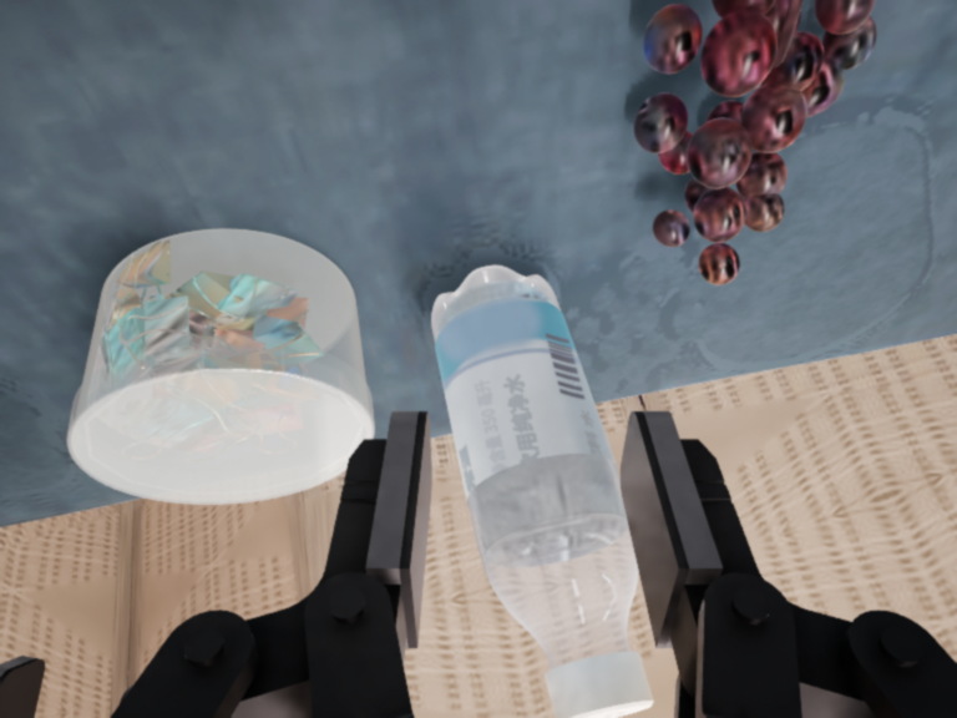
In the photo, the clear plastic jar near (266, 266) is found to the left of the gripper.
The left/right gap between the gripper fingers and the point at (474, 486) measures 1.1 centimetres left.
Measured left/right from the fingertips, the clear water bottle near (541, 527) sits 1.0 centimetres right.
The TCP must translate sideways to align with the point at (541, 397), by 1.2 centimetres right.
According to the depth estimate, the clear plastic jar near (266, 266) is 25.1 centimetres from the camera.
